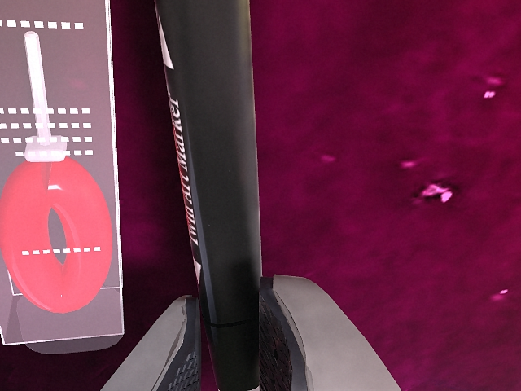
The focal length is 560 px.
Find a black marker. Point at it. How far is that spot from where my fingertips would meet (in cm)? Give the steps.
Where the fingertips would meet: pixel (232, 296), depth: about 13.5 cm
Black marker: pixel (204, 88), depth: about 9.1 cm
Forward = object depth - fingertip depth = 9.1 - 13.5 = -4.4 cm
Right of the fingertips: about -0.2 cm
Down from the fingertips: about -4.2 cm
Total distance = sqrt(forward^2 + right^2 + down^2) = sqrt((-4.4)^2 + (-0.2)^2 + (-4.2)^2) = 6.1 cm
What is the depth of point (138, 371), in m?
0.108
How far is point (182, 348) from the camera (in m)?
0.112
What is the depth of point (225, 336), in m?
0.129
